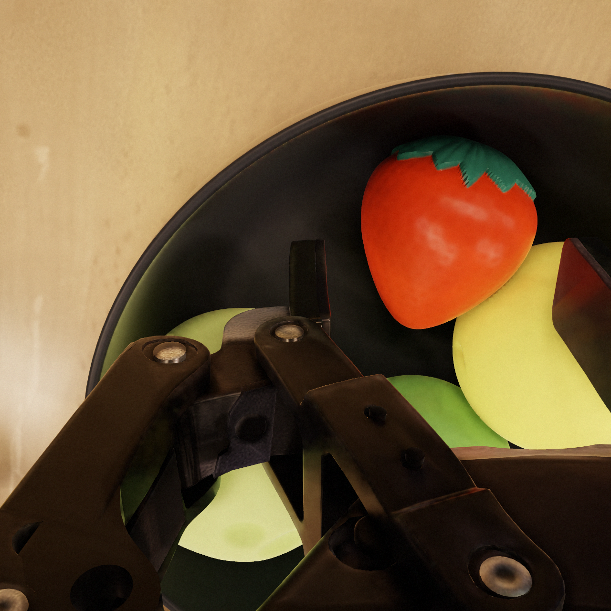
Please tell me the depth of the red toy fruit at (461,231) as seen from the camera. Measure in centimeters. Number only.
16.9
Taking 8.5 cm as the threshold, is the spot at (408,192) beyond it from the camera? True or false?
true
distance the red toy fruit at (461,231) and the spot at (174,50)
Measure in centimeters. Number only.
8.7
